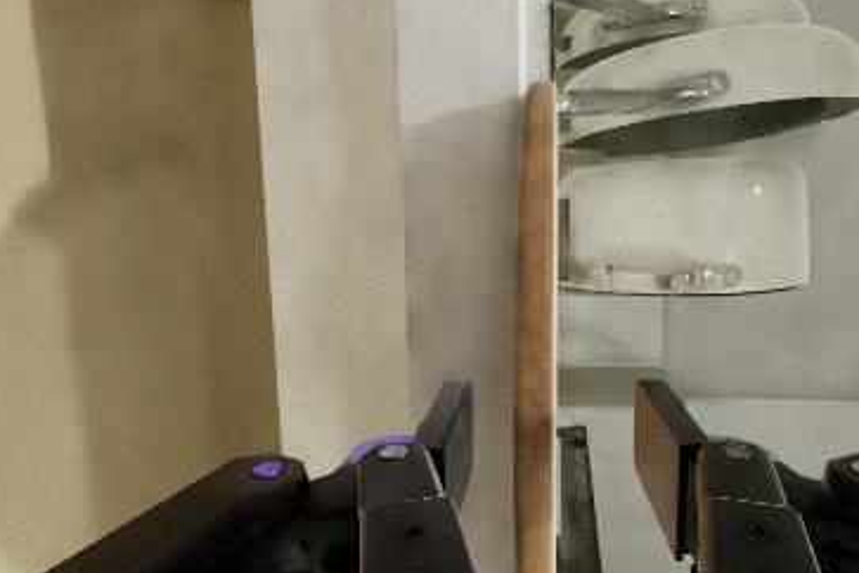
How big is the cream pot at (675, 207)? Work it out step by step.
Real size ≈ 22.0 cm
Edge pixels: (570, 226), (806, 226)
Apparent size = 806 - 570 = 236 px
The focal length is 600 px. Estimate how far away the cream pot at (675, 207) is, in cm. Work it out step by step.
Distance = focal length · real size / apparent size = 600 · 22.0 / 236 = 55.9 cm
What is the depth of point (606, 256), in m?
0.562
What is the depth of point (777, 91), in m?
0.473
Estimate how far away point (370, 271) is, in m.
0.221
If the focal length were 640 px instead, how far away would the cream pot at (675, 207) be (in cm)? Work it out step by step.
Distance = focal length · real size / apparent size = 640 · 22.0 / 236 = 59.7 cm
